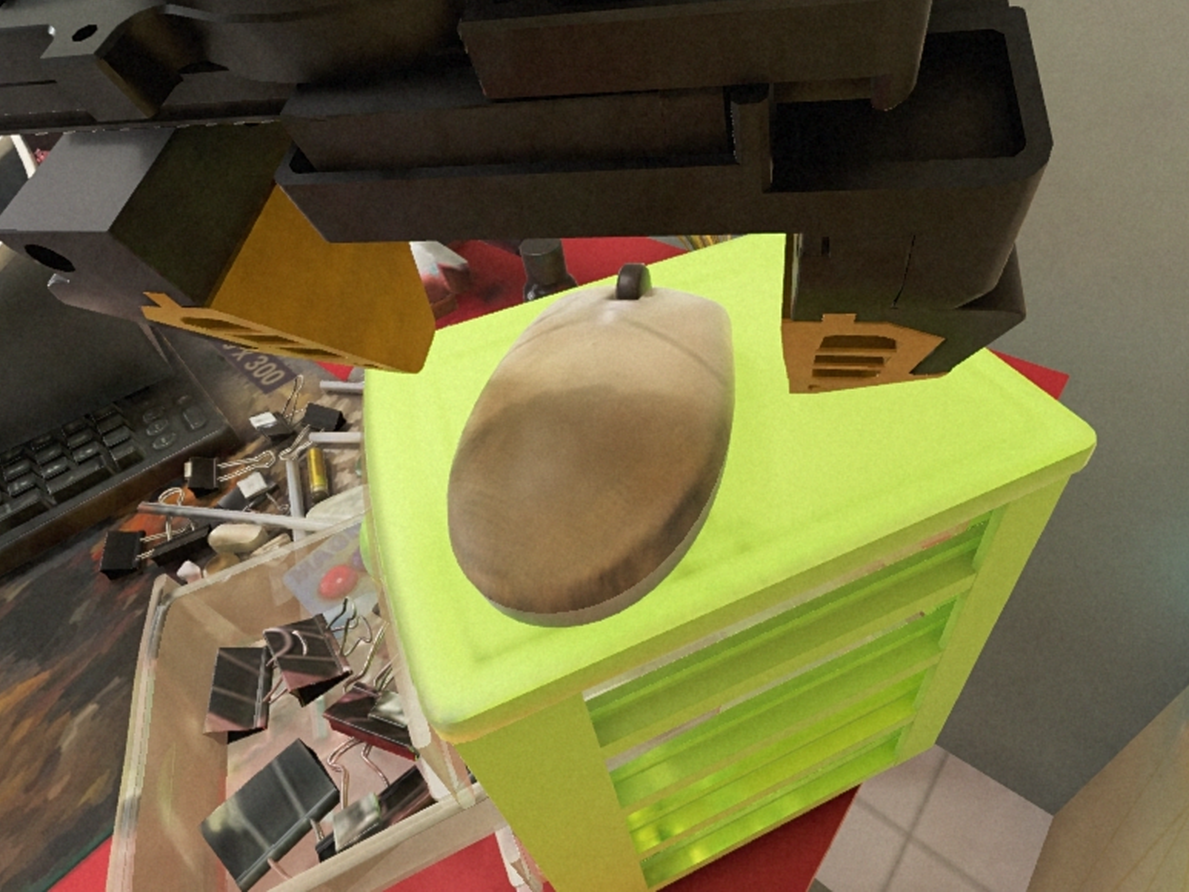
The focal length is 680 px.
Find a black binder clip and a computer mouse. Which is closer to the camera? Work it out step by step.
Black binder clip: pixel (311, 682), depth ≈ 23.5 cm
Computer mouse: pixel (551, 535), depth ≈ 12.9 cm
Compare the depths: 12.9 < 23.5
Closer: computer mouse
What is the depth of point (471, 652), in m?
0.144
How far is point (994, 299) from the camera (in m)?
0.072
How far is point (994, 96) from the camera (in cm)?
6.3
